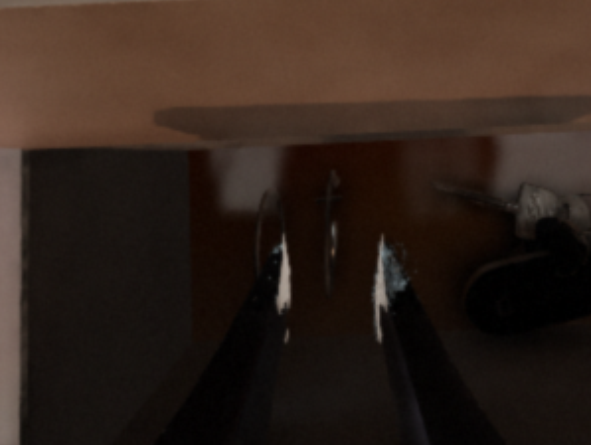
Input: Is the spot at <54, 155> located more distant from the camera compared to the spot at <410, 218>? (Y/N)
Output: N.
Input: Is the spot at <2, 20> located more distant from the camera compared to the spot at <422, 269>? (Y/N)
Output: N.
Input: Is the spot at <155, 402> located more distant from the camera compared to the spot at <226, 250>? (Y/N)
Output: N.
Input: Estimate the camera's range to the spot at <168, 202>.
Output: About 19.5 centimetres.
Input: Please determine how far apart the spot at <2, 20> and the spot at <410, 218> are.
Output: About 20.0 centimetres.
